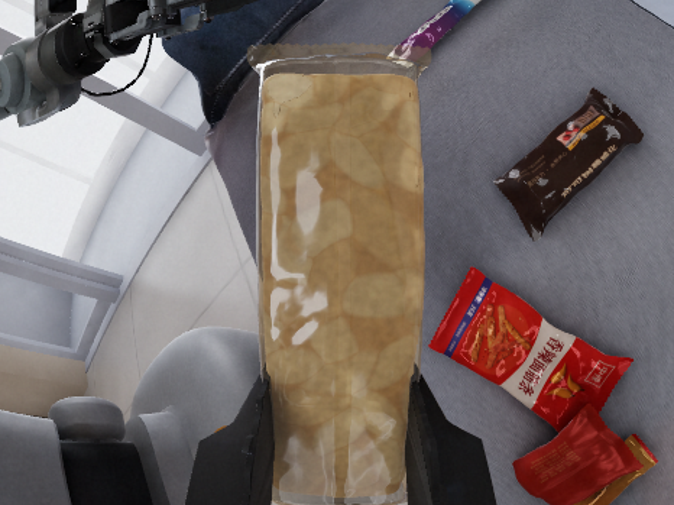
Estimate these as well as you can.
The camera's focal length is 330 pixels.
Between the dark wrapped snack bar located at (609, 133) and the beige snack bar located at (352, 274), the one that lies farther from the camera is the dark wrapped snack bar.
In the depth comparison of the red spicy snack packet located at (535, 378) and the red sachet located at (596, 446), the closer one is the red sachet.
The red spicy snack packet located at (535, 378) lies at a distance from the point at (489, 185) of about 13.9 cm.
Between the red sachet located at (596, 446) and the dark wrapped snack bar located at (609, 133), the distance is 19.5 cm.
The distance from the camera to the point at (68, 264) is 130.5 cm.
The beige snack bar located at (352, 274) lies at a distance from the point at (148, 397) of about 67.6 cm.
